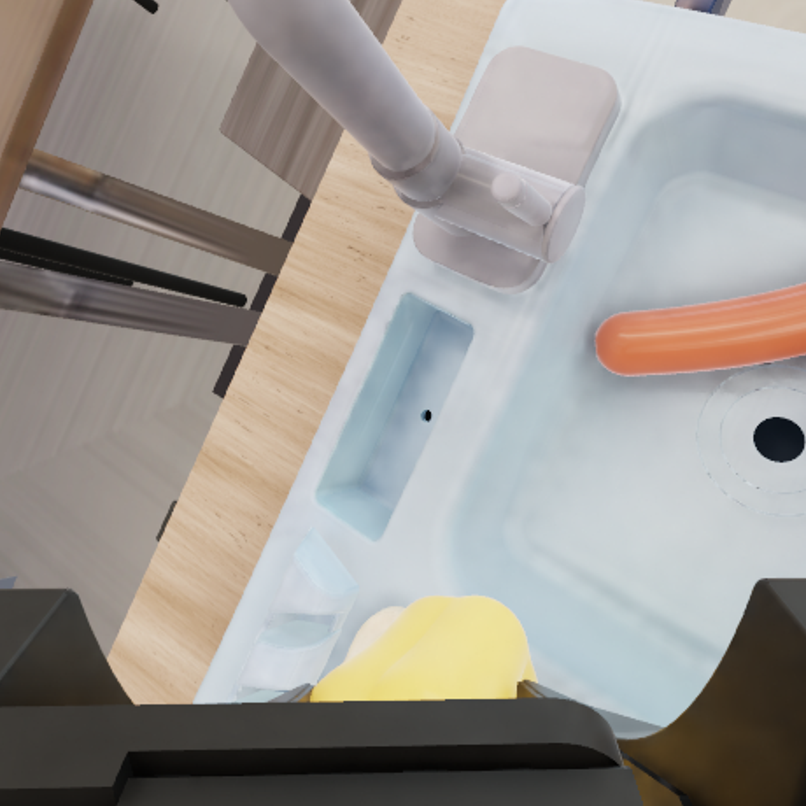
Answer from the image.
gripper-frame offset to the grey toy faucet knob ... right 1.7 in, then up 3.7 in, then forward 3.1 in
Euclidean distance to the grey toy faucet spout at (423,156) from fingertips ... 5.5 in
